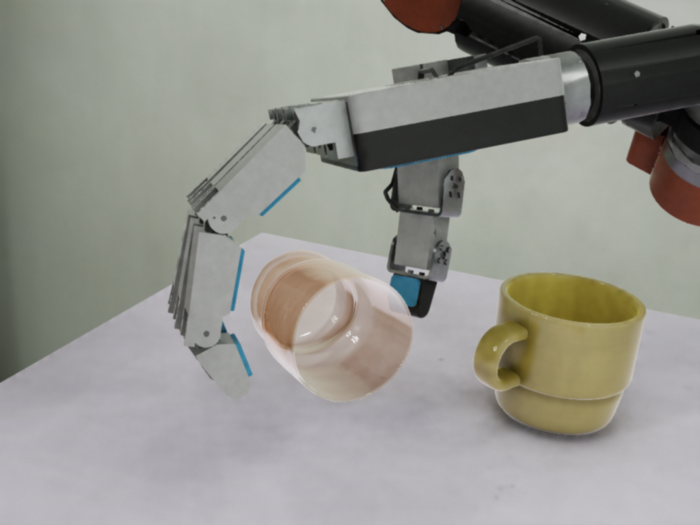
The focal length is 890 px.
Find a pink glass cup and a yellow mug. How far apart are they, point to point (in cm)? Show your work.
Pink glass cup: pixel (329, 299), depth ≈ 60.8 cm
Yellow mug: pixel (548, 338), depth ≈ 49.1 cm
Difference across the image ≈ 12.5 cm
Depth difference = 60.8 - 49.1 = 11.7 cm
Total distance = √(difference across the image² + depth difference²) = √(12.5² + 11.7²) = 17.1 cm
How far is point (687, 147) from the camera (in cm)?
56.7
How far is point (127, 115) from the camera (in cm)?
129.4
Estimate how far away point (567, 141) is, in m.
1.078
